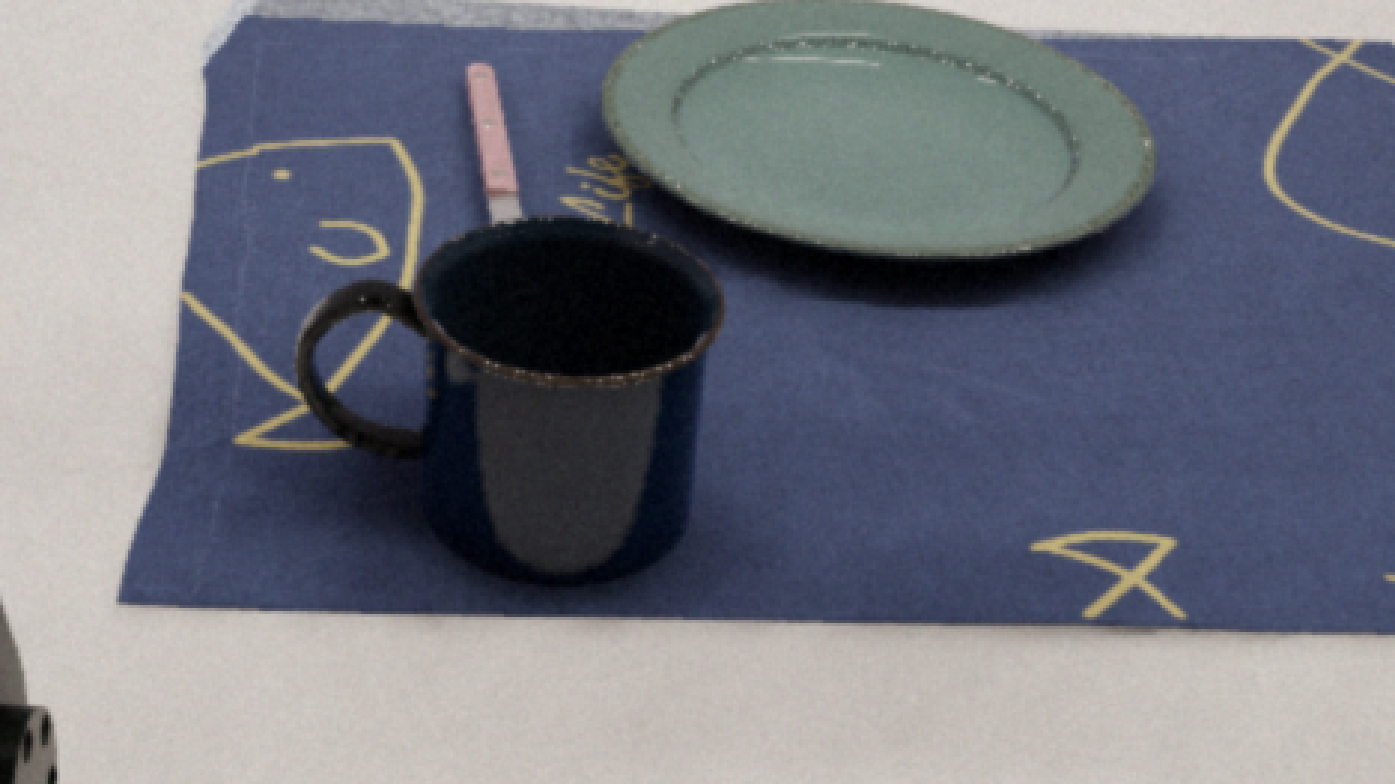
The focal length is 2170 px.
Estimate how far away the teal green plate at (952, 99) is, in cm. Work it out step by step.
True span ≈ 22.2 cm
Edge pixels: (599, 94), (1155, 164)
Apparent span = √((1155 − 599)² + (164 − 94)²) = 560 px
Distance = focal length × true span ÷ apparent span = 2170 × 22.2 ÷ 560 = 86.0 cm
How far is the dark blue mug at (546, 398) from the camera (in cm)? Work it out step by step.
True span ≈ 12.3 cm
Edge pixels: (295, 354), (700, 425)
Apparent span = √((700 − 295)² + (425 − 354)²) = 411 px
Distance = focal length × true span ÷ apparent span = 2170 × 12.3 ÷ 411 = 64.9 cm
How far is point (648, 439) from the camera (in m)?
0.632
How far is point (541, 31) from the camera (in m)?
0.967
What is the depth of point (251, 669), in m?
0.625
